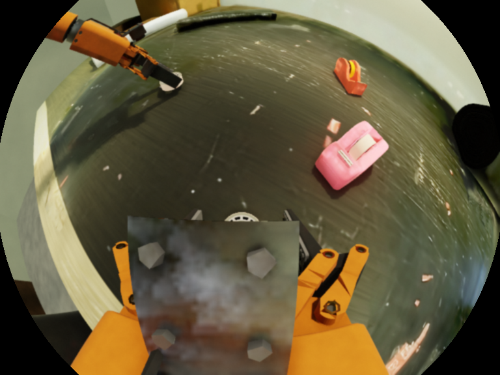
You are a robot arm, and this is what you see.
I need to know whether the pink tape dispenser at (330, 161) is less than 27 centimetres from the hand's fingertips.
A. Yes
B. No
A.
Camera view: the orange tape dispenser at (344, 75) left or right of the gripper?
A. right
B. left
A.
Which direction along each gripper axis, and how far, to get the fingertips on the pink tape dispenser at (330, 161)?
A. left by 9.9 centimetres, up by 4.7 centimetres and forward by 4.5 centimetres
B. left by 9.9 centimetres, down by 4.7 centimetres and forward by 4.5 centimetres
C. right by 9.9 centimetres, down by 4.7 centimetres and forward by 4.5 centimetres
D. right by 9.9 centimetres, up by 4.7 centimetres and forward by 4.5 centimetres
D.
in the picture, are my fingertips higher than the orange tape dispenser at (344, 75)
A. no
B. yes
A.
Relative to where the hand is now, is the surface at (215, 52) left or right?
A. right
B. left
B.
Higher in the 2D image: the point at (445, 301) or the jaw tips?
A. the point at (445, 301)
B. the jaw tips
B.
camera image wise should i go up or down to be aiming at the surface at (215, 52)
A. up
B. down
A.
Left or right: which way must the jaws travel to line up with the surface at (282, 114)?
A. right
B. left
A.
